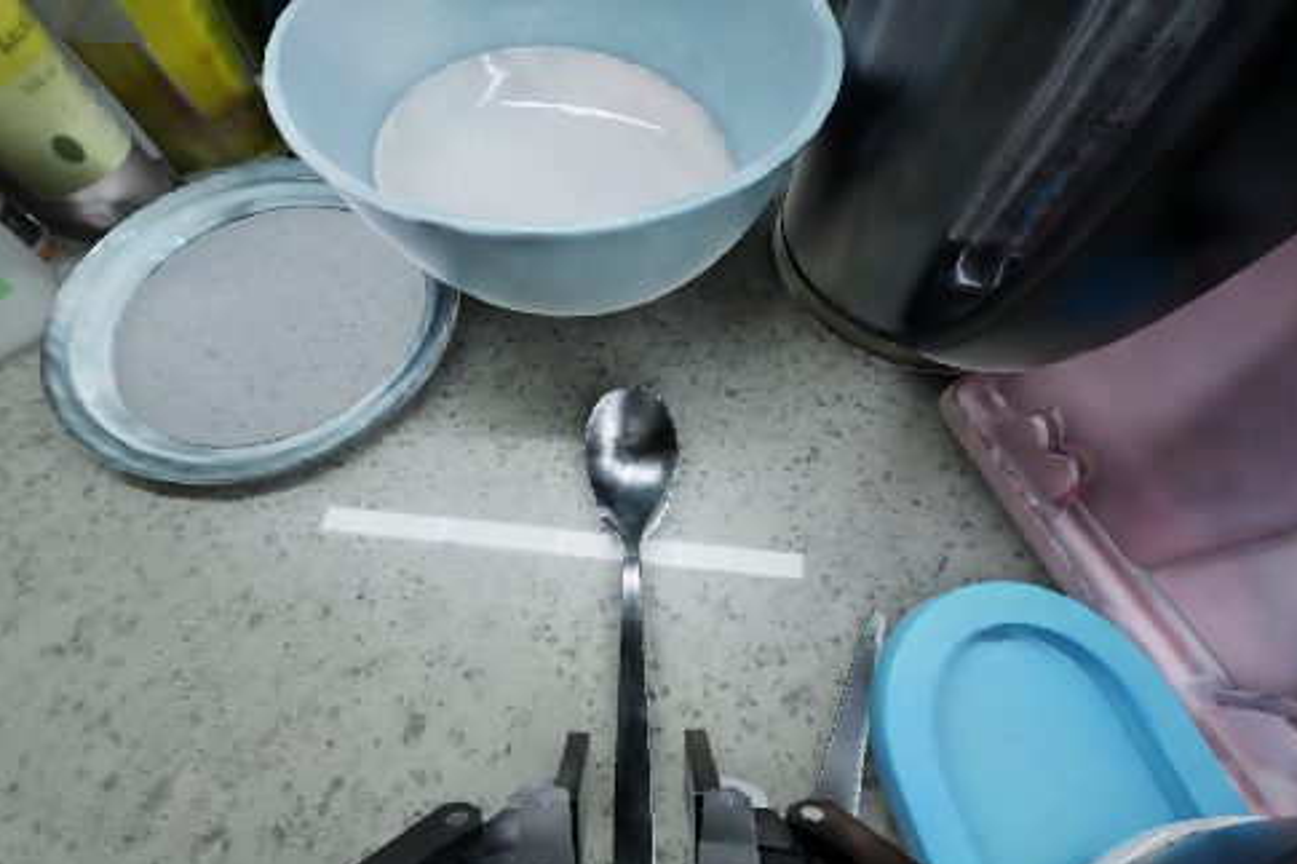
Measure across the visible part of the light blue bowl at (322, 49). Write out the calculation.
Real size ≈ 16.1 cm
Opposite edges: (296, 157), (796, 157)
Apparent size = 796 - 296 = 500 px
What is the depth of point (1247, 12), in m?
0.09
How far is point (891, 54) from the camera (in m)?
0.17
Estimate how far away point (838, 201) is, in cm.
21.6
